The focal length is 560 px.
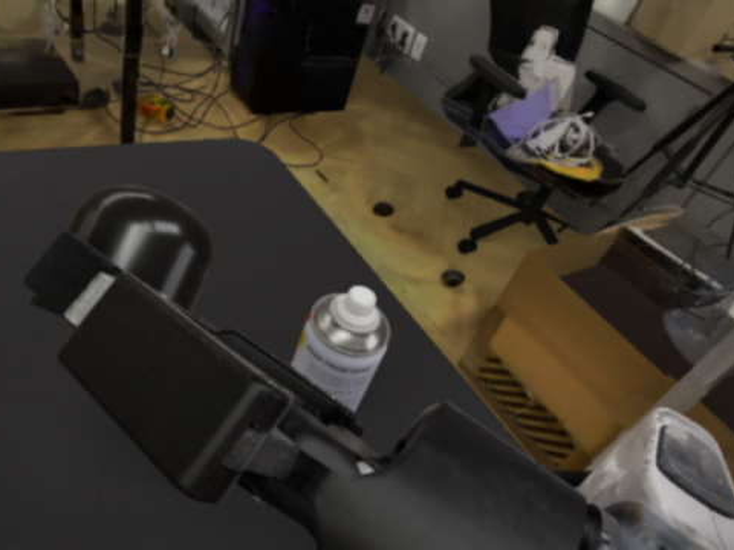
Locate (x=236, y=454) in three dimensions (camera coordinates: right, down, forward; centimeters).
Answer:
(-2.7, 3.7, 11.4)

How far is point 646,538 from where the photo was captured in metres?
0.136

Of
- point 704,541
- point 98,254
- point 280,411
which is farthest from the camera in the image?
point 98,254

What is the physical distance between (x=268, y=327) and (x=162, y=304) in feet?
1.262

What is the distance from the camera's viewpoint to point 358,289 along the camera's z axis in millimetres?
331

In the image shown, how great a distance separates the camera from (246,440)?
11.5 centimetres

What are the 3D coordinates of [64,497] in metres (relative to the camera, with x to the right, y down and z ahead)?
(-0.194, 0.143, 0.349)

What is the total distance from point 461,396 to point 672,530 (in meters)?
0.382

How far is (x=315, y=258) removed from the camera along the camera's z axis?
0.604 m

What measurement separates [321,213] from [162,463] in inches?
22.46

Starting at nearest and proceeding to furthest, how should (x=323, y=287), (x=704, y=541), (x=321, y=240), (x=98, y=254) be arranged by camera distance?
(x=704, y=541) < (x=98, y=254) < (x=323, y=287) < (x=321, y=240)

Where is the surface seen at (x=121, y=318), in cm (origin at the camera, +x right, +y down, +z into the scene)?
(-5.9, 1.0, 13.2)

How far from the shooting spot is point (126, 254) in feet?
0.589

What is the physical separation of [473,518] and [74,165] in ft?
1.970

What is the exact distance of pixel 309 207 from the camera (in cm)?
67.2

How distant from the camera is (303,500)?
5.33 inches

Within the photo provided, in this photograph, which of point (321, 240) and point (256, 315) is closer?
point (256, 315)

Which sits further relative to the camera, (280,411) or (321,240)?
(321,240)

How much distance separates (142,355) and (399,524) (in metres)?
0.071

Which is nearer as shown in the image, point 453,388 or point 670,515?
point 670,515

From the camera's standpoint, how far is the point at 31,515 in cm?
33.5

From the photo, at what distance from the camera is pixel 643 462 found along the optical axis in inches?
6.84

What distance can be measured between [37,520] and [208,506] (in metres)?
0.104
